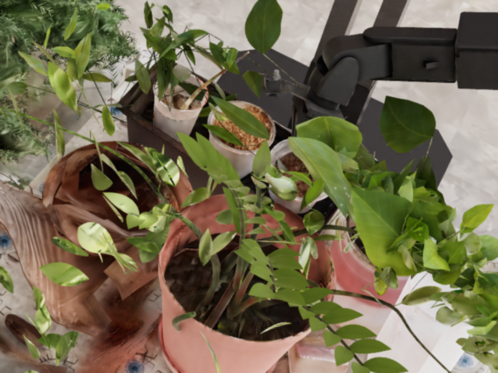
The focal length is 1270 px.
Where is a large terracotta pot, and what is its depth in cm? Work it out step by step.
Pixel: (267, 302)
Opposite edges: (162, 299), (352, 229)
Span in pixels = √((352 − 162)² + (299 − 229)²) = 202 px
Actual span ≈ 28.9 cm
Distance from the camera = focal length × actual span ÷ span in pixels = 1270 × 28.9 ÷ 202 = 181.7 cm
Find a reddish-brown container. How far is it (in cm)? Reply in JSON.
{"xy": [85, 158], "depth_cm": 209.7}
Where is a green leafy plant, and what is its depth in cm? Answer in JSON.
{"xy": [317, 136], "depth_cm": 185.2}
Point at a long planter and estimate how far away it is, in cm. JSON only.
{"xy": [136, 113], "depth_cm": 219.8}
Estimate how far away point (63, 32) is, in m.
3.100
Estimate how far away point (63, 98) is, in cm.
181.2
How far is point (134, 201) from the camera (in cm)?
213.4
